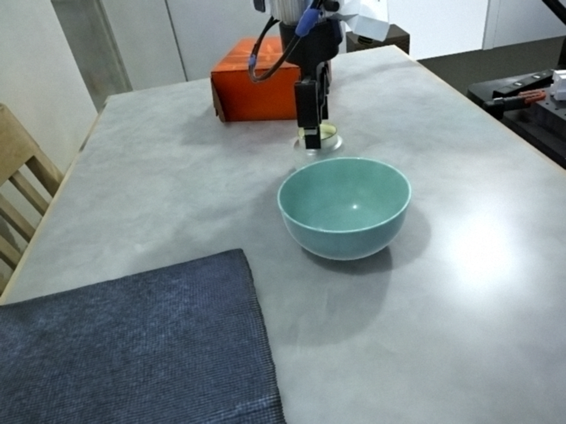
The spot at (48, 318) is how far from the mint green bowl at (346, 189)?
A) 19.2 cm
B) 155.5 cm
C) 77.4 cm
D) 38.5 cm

D

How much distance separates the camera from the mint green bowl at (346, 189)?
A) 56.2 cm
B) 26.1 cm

A

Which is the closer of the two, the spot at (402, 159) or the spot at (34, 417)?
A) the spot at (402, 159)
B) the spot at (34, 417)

B

